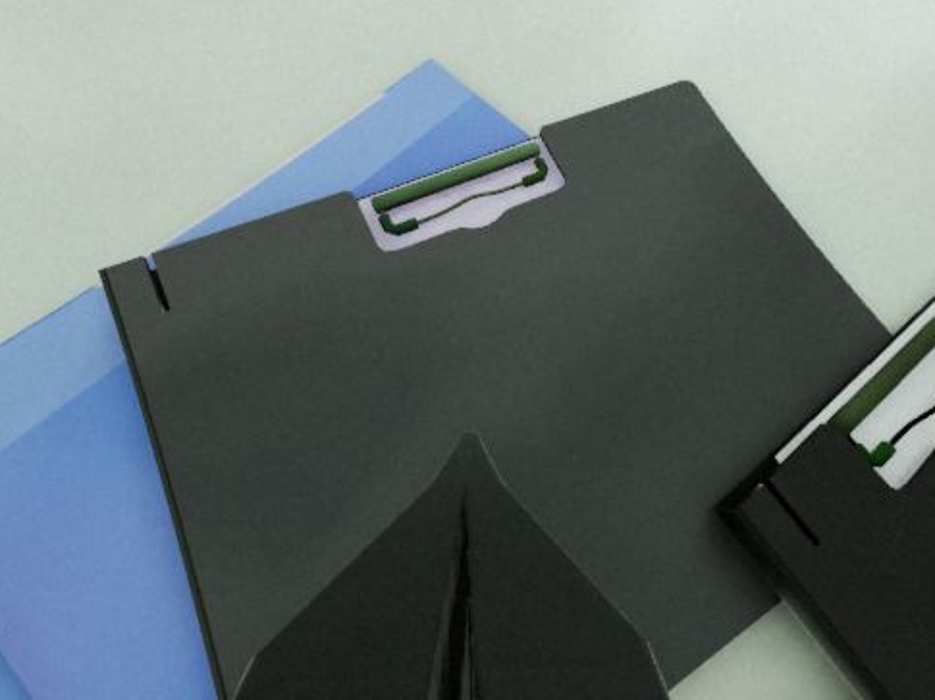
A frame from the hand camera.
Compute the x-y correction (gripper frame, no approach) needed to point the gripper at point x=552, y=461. Right by 3.3 centimetres, then down by 3.4 centimetres.
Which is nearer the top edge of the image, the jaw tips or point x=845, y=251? Point x=845, y=251.
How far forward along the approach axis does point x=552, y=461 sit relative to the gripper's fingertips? 2.8 centimetres.
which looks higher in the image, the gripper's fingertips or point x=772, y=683 The gripper's fingertips.
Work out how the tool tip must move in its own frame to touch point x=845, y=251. Right by 20.9 centimetres, then up by 3.9 centimetres, then forward by 10.2 centimetres.
